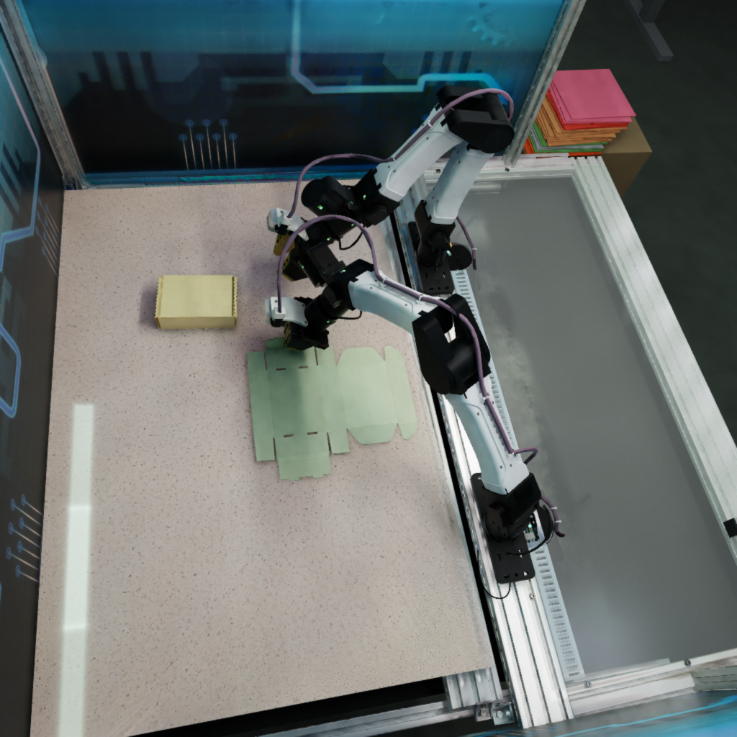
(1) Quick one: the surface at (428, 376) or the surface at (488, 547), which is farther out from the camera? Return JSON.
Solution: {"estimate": "surface at (488, 547)"}
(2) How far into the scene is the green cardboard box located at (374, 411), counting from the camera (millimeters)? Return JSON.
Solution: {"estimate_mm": 1240}
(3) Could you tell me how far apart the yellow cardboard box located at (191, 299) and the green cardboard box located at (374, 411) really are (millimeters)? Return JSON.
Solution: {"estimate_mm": 430}
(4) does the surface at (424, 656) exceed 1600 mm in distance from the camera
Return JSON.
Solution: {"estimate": false}
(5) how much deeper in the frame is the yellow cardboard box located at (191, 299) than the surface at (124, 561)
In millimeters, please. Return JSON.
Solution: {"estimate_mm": 211}
